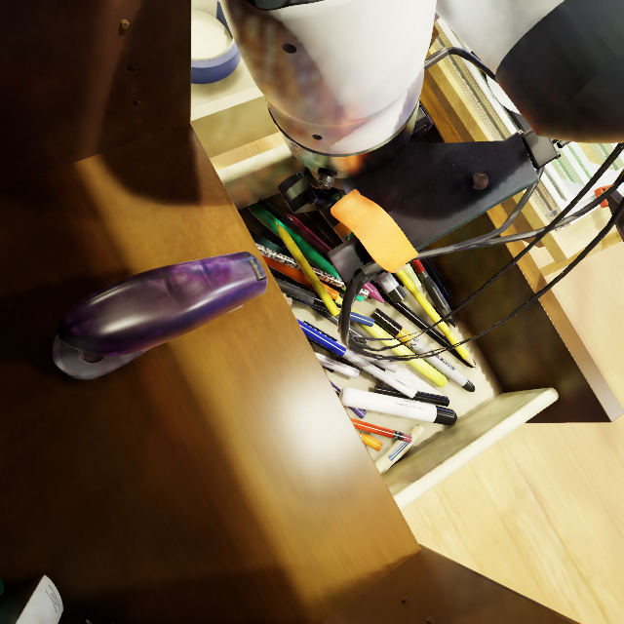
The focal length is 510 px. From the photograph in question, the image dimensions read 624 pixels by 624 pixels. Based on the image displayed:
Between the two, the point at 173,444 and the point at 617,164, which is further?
the point at 617,164

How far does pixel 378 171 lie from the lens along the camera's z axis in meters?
0.32

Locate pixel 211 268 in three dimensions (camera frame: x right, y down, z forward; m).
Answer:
(-0.057, -0.025, 0.289)

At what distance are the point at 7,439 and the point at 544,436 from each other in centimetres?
160.2

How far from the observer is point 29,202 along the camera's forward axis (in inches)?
12.63

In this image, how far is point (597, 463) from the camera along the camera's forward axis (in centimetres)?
160.2

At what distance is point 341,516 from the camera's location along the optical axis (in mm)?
323

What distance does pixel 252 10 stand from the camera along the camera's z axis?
0.567ft

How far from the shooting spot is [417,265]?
1.647ft

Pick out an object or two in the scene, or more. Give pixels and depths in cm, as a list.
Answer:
- board marker (420, 410): 46.0 cm
- wine red pen (303, 230): 47.1 cm

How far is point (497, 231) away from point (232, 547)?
10.47 inches

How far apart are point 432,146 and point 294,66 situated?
0.503 ft

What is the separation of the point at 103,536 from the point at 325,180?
0.24 meters

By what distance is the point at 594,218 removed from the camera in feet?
2.98

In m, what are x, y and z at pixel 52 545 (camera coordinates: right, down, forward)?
(-0.145, 0.130, 0.283)

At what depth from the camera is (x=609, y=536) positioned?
1.56 meters

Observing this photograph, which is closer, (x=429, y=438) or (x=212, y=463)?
(x=212, y=463)

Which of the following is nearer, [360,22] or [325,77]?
[360,22]
